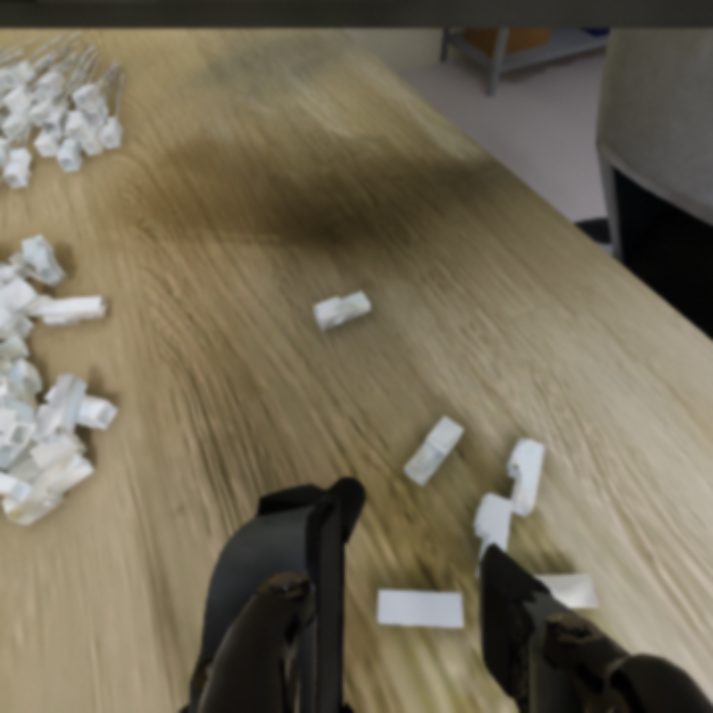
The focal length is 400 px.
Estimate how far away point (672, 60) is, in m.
0.21
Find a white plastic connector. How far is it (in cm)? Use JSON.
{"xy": [391, 603], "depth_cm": 12.4}
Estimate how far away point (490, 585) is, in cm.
9.9
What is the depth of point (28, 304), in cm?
19.4
